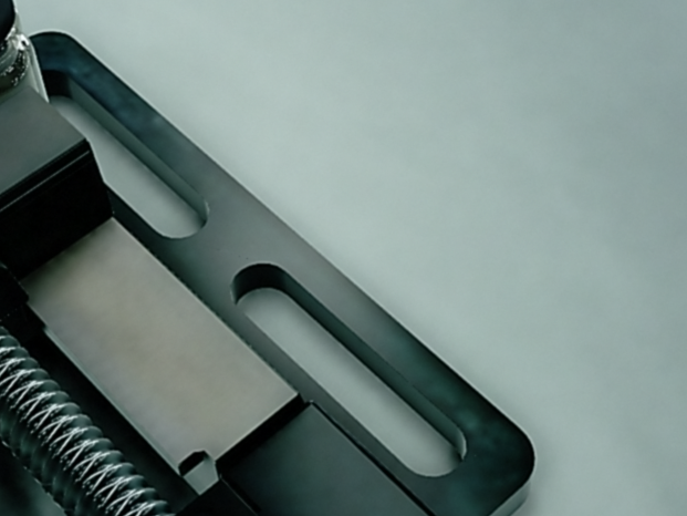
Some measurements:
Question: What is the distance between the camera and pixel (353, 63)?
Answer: 333mm

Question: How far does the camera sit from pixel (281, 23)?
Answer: 341mm

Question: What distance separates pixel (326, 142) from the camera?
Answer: 320mm

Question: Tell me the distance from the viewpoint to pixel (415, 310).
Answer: 294mm

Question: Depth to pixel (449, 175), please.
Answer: 314mm

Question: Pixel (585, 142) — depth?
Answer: 318mm

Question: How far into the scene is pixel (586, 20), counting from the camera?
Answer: 339mm

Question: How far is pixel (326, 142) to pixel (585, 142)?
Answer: 55mm

